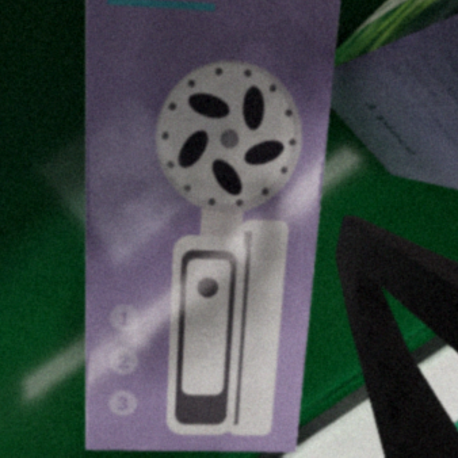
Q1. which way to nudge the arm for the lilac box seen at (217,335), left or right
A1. It's right for the lilac box seen at (217,335).

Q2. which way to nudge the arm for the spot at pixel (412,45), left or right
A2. It's right for the spot at pixel (412,45).

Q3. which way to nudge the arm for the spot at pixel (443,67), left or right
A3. It's right for the spot at pixel (443,67).

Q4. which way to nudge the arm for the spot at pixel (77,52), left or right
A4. It's left for the spot at pixel (77,52).

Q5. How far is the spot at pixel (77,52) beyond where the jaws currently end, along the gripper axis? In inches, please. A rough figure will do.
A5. I'd say 4 inches.

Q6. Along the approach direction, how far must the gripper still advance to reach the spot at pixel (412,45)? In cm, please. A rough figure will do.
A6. Approx. 2 centimetres.

